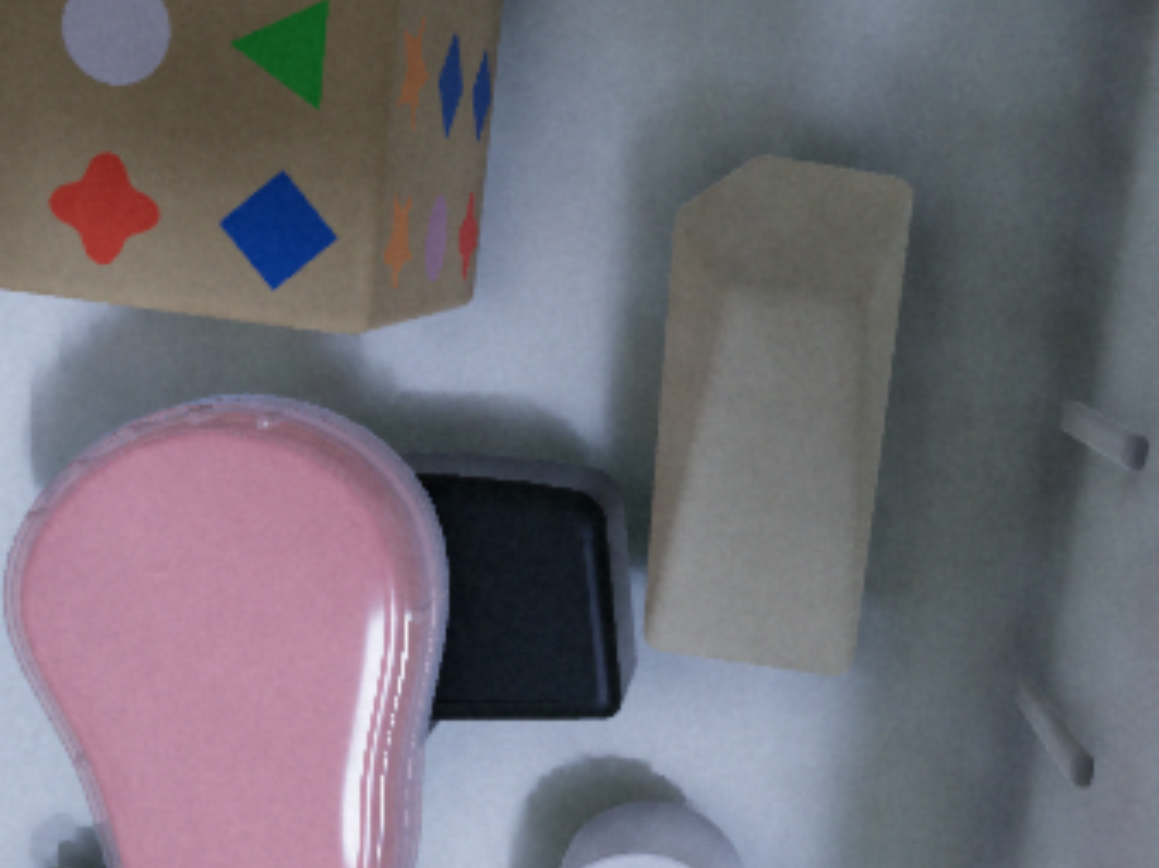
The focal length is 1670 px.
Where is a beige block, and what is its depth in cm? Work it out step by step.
Position in the image: (804, 351)
Endpoints: (736, 661), (800, 162)
Size in the image = sqrt((800 - 736)^2 + (661 - 162)^2) = 503 px
Real size ≈ 6.0 cm
Distance from the camera = focal length * real size / size in the image = 1670 * 6.0 / 503 = 19.9 cm
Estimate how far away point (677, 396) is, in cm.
19.5
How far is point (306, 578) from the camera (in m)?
0.192
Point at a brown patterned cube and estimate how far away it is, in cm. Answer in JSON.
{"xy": [190, 108], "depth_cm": 16.9}
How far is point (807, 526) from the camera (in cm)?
19.1
